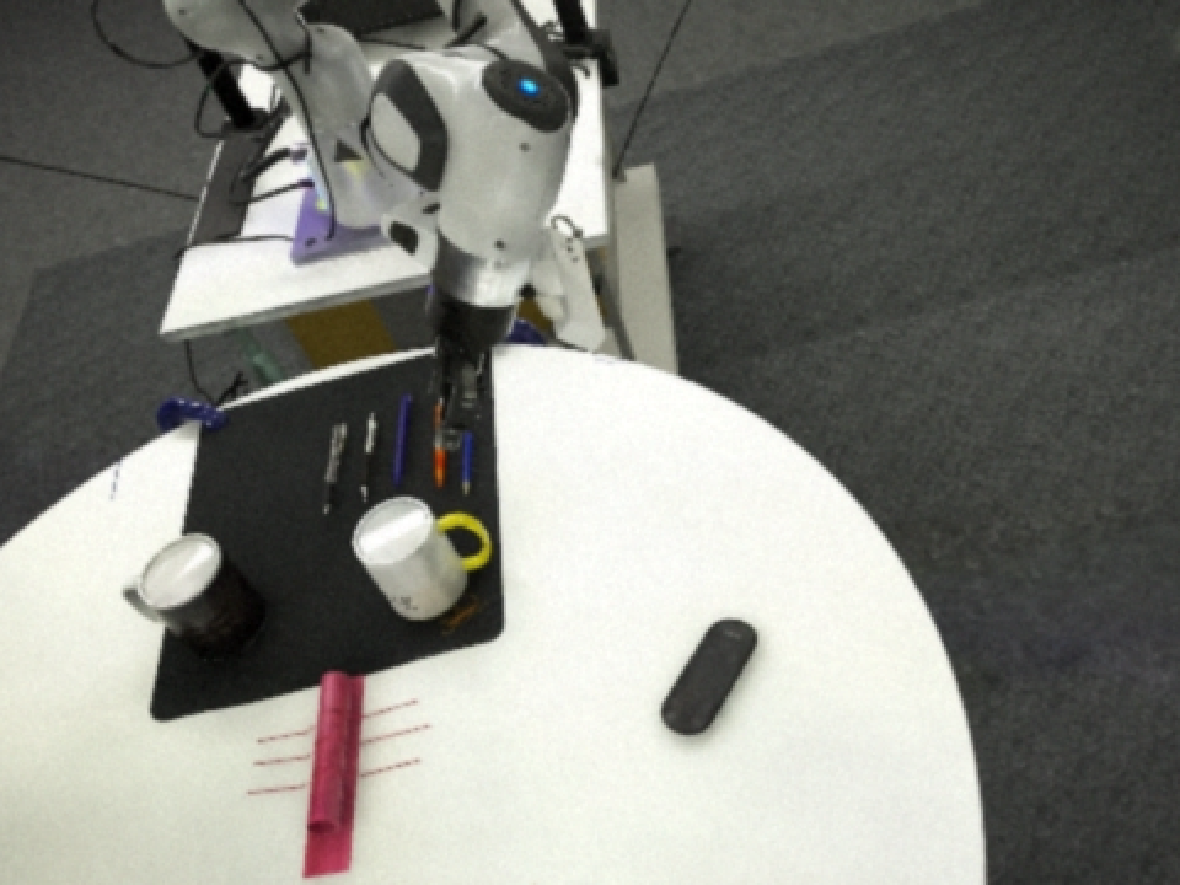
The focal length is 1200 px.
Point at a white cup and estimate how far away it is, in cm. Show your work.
Position in the image: (404, 551)
Edges: (377, 506), (461, 590)
Span in pixels = sqrt((461 - 377)**2 + (590 - 506)**2) = 119 px
True span ~ 11.7 cm
Depth = focal length * true span / span in pixels = 1200 * 11.7 / 119 = 118.0 cm
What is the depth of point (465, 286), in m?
0.956
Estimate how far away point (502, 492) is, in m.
1.283
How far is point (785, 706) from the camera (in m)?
1.042
